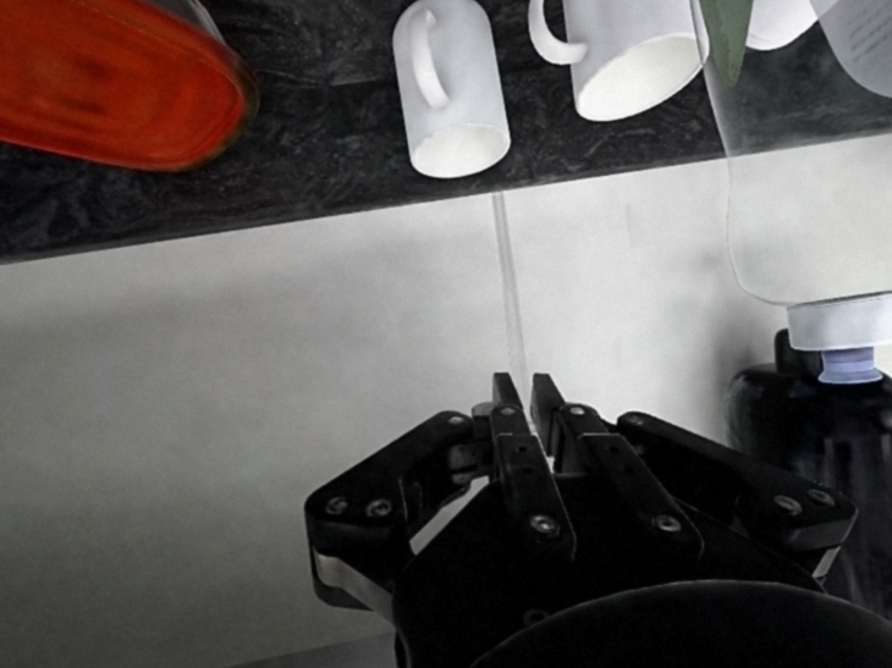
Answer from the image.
What's the distance from the claw tips to the white mug at x=461, y=65?
(1) 0.658 meters
(2) 0.231 meters
(3) 1.108 meters
(4) 0.390 meters
-> 2
